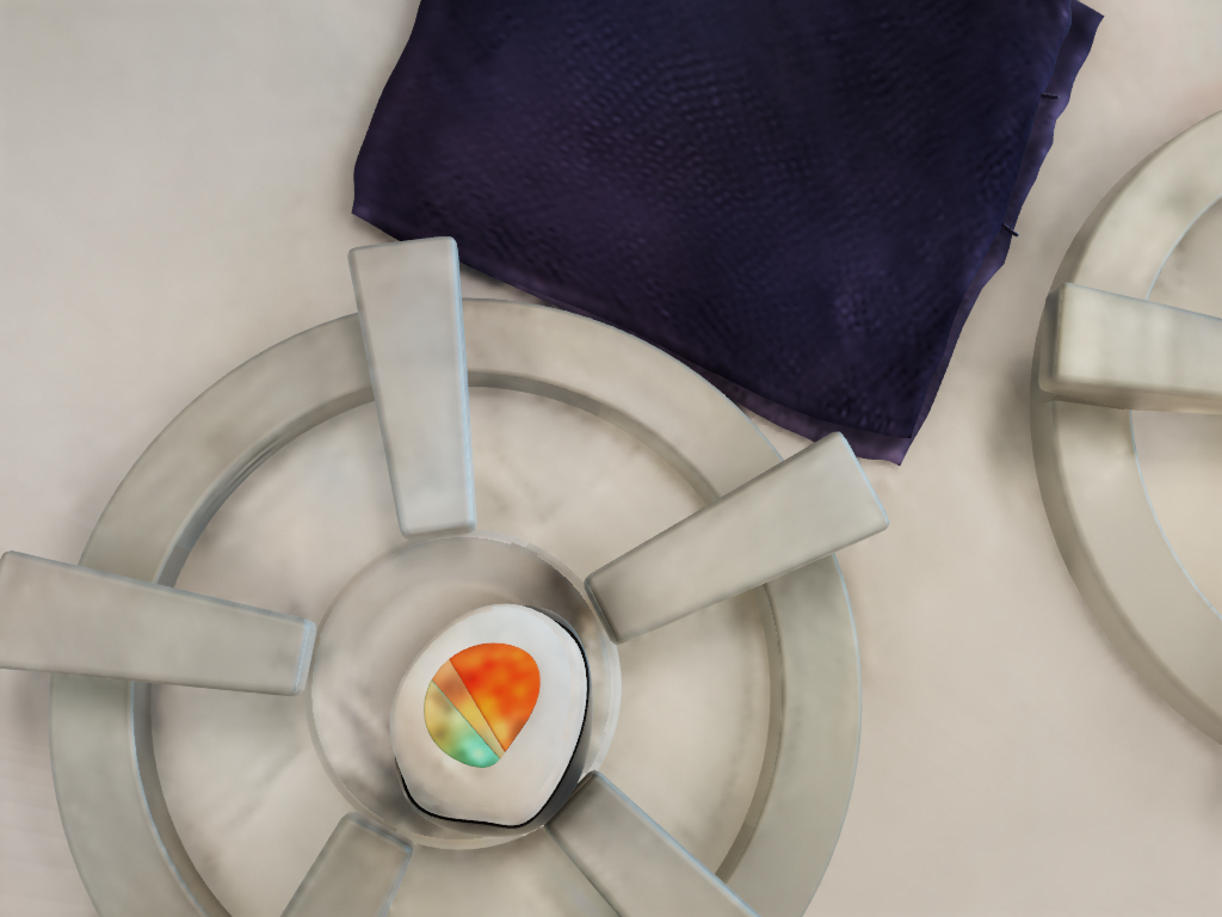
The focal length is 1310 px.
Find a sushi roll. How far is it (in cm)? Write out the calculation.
Position in the image: (531, 713)
Endpoints: (491, 605), (491, 837)
Size in pixels = 837 - 605 = 232 px
Real size ≈ 3.4 cm
Depth = focal length * real size / size in pixels = 1310 * 3.4 / 232 = 19.2 cm
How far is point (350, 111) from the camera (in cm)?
23.6
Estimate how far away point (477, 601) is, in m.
0.21
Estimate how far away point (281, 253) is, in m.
0.23
